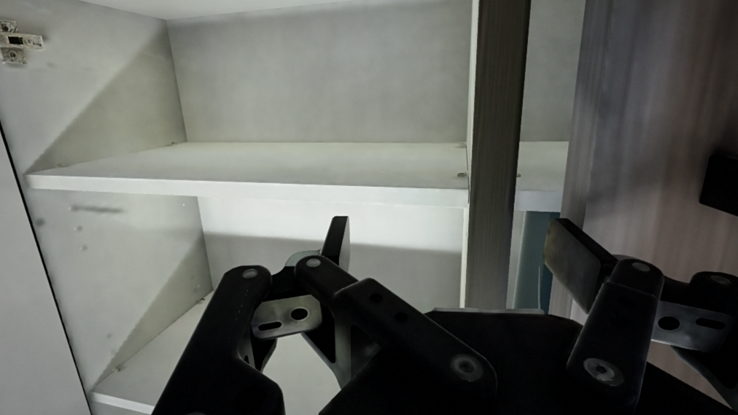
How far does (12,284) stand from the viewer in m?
0.458

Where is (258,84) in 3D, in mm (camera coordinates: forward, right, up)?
(661, -209, 233)

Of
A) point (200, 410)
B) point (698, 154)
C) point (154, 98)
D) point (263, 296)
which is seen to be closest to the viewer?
point (200, 410)

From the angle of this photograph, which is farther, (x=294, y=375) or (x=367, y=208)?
(x=367, y=208)

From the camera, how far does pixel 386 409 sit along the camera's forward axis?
69mm

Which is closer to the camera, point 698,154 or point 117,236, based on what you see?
point 698,154

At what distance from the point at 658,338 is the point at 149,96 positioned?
2.506ft

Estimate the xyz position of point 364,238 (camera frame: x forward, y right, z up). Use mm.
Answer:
(708, -9, -58)

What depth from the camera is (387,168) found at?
16.56 inches

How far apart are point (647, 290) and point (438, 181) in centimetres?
26.0

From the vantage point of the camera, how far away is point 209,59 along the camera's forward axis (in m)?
0.669

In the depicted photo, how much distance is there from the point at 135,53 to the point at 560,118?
723 millimetres

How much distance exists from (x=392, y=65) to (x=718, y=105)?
0.509m

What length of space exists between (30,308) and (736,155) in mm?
701

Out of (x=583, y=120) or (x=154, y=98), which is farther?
(x=154, y=98)

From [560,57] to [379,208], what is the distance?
383 millimetres

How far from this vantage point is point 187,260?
0.762 m

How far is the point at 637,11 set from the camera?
123 mm

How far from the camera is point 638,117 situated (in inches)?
5.30

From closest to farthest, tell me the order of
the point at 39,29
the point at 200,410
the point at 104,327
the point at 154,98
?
the point at 200,410, the point at 39,29, the point at 104,327, the point at 154,98

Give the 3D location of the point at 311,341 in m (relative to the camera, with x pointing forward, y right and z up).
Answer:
(0.114, -0.018, -0.042)

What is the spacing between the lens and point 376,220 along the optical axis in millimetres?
690

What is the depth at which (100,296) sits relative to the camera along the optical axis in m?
0.581
